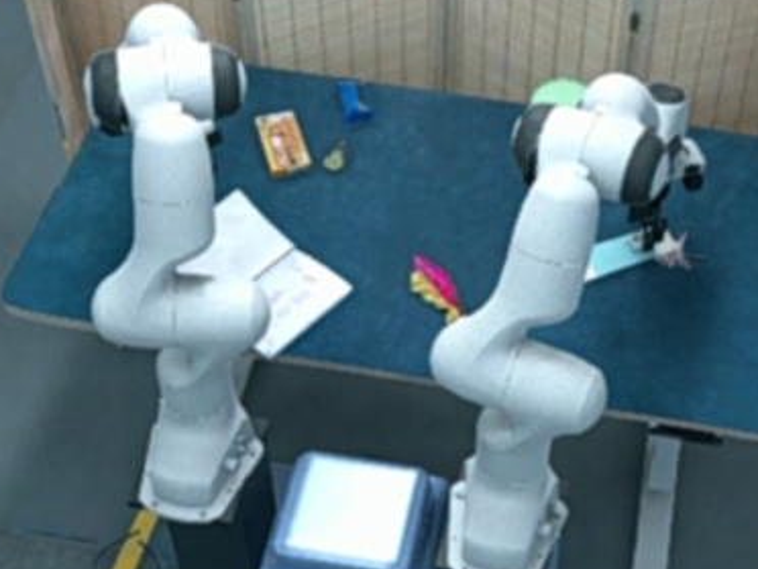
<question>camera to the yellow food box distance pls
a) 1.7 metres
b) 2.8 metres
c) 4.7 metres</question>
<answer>b) 2.8 metres</answer>
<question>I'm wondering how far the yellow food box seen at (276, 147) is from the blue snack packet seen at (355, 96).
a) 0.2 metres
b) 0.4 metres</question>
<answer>a) 0.2 metres</answer>
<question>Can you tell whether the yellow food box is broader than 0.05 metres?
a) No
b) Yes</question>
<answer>b) Yes</answer>
